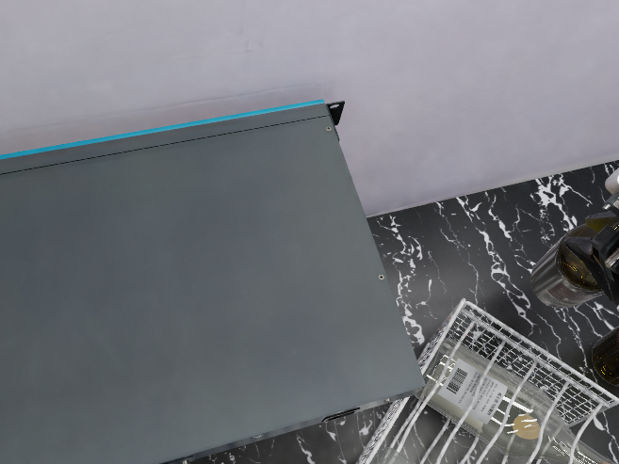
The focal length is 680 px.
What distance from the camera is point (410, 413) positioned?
84.9 cm

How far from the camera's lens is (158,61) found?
0.589 m

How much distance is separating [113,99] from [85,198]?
9.7 cm

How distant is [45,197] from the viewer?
0.580m

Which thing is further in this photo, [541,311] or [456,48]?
[541,311]

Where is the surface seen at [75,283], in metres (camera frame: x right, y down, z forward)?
(-0.190, 0.042, 0.552)

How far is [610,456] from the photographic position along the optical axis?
0.851m

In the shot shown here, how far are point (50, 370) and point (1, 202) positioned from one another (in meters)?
0.153

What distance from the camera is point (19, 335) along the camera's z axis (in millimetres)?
529

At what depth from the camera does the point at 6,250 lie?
0.556 metres

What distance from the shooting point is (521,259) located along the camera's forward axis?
3.210ft

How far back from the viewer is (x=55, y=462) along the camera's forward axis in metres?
0.495

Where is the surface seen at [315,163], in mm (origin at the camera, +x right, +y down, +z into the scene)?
(5, -64, 629)

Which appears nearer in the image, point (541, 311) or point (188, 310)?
point (188, 310)

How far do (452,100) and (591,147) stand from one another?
1.179 feet

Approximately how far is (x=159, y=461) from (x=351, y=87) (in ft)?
1.329

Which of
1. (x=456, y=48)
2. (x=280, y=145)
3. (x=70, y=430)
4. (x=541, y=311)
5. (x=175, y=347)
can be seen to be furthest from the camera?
(x=541, y=311)
